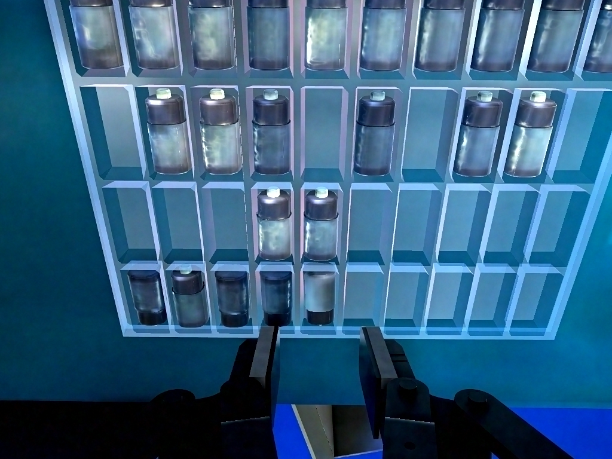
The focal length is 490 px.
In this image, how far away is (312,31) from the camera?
137 mm

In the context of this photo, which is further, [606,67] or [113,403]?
[113,403]

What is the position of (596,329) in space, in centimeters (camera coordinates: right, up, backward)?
(12.3, -4.3, -20.6)

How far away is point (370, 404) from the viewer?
15.9 cm

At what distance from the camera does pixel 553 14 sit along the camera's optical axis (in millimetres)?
134

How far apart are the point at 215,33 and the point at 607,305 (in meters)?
0.184

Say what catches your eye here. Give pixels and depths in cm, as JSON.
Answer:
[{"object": "dark translucent container", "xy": [226, 289], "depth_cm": 18.1}, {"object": "translucent grey cylinder", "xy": [176, 160], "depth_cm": 15.6}]

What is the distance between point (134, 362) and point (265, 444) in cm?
12.6

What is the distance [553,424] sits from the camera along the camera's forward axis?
4.449ft

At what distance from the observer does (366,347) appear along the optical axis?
0.553 ft

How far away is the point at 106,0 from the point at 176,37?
0.067ft

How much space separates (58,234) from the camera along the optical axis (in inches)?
7.23

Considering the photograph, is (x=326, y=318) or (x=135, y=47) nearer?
(x=135, y=47)

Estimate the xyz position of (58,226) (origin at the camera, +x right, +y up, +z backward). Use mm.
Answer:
(-93, 1, -182)

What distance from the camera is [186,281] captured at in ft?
0.589

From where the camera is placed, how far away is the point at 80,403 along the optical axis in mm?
299

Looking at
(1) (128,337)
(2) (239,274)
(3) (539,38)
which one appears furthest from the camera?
(1) (128,337)

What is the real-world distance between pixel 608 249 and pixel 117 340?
0.203m
